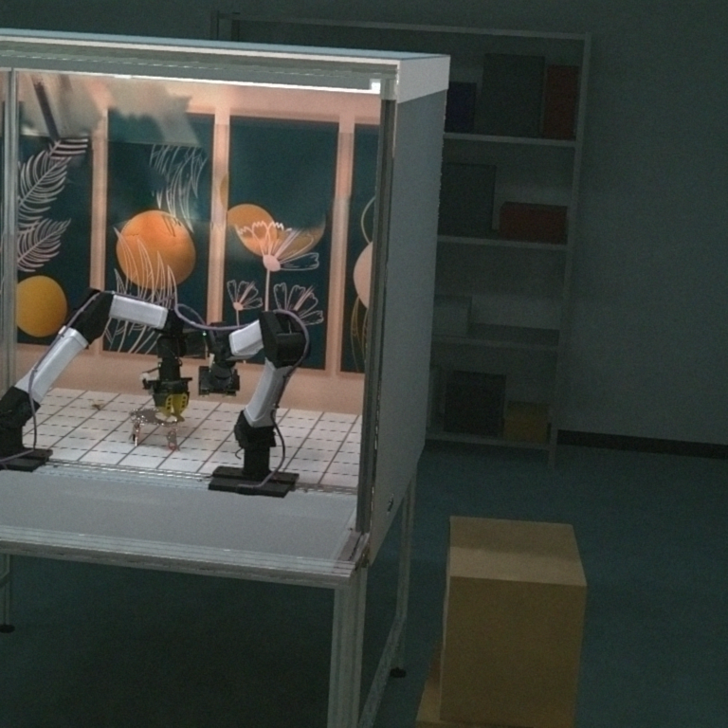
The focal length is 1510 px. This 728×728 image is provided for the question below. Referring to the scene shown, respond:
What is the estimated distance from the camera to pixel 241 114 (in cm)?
422.2

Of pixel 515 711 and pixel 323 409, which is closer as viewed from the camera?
pixel 515 711

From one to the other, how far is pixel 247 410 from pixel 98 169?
3.686 ft

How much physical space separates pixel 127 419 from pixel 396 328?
40.70 inches

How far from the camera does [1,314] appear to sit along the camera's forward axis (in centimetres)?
440.9

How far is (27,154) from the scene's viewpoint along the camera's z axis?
433.4 cm

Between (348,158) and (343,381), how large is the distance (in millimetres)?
634

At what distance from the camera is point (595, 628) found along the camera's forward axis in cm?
490.7

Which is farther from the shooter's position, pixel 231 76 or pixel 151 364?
pixel 151 364

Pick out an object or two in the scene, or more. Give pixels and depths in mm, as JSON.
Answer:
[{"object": "carton", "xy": [494, 572], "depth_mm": 3124}]

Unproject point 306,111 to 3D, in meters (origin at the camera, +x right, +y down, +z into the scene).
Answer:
(-0.159, -0.700, 4.194)

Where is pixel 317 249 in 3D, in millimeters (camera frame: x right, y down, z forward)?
(-132, -322, 4270)

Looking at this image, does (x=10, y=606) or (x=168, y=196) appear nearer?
(x=168, y=196)

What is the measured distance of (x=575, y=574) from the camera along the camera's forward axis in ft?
10.286

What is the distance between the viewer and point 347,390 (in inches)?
170.97

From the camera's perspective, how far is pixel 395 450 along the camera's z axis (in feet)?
11.758

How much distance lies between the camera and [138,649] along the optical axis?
4536mm

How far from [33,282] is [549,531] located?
1.813m
